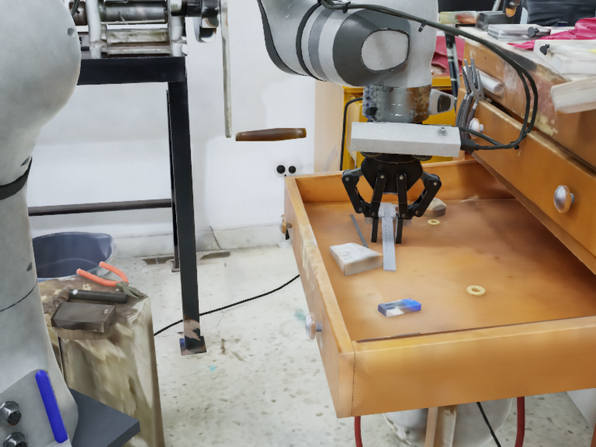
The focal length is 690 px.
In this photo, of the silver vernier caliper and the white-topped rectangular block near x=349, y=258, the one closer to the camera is the white-topped rectangular block.
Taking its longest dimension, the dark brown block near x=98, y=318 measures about 11.0 centimetres.
